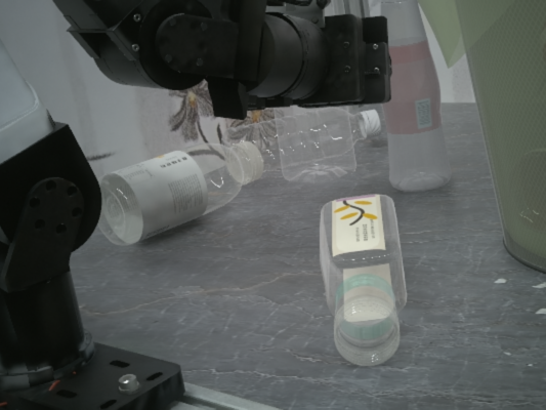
Depth check: which is nearer the camera, the surface at x=26, y=210 or the drink container at x=208, y=168?
=> The surface at x=26, y=210
How far is the surface at x=168, y=19 from where the picture was taken?
=> About 59.0 centimetres
How far is the clear plastic bottle at x=354, y=262 from where the picture was taken?
=> About 61.6 centimetres
Say how far the drink container at x=208, y=168 is from the surface at x=168, y=19.
=> About 32.9 centimetres
what depth is the surface at x=70, y=107 at
=> About 101.5 centimetres
Please identify which of the surface at x=186, y=139 and the surface at x=236, y=59 is nearest the camera.
=> The surface at x=236, y=59
How far does the camera sit from the surface at x=141, y=4?
=> About 58.4 centimetres
